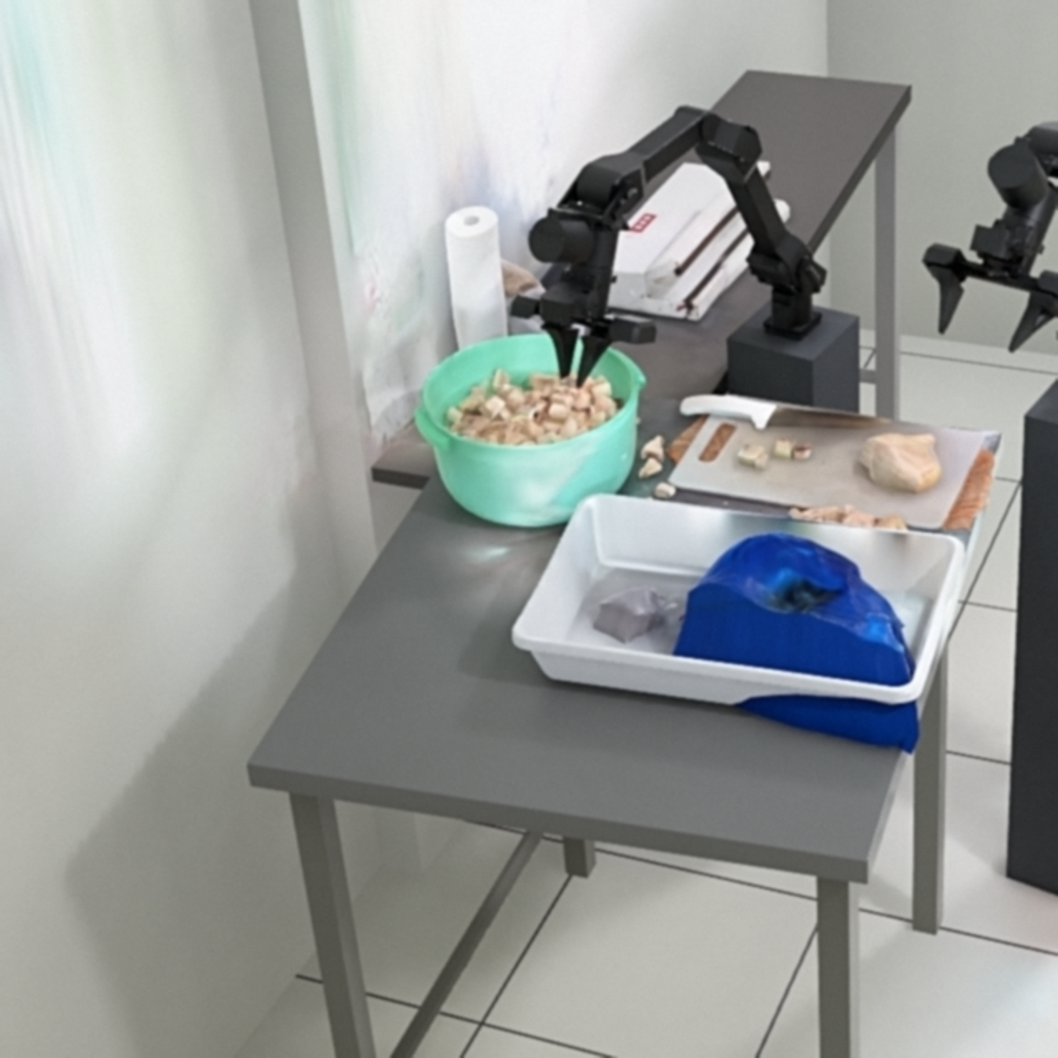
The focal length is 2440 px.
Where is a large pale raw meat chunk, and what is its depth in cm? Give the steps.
Location: (922, 467)
Edge pixels: (862, 464), (939, 464)
Size in the image = 939 - 862 = 77 px
Physical size ≈ 10.2 cm
Depth = focal length · physical size / size in the image = 2440 · 10.2 / 77 = 323.2 cm
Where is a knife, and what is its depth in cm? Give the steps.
Location: (750, 409)
Edge pixels: (682, 404), (860, 429)
Size in the image = √((860 - 682)² + (429 - 404)²) = 180 px
Physical size ≈ 24.6 cm
Depth = focal length · physical size / size in the image = 2440 · 24.6 / 180 = 333.5 cm
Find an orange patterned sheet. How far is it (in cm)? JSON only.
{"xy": [971, 507], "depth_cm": 309.4}
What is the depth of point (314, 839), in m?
2.880
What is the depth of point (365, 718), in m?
2.846
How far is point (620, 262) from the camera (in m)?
3.702
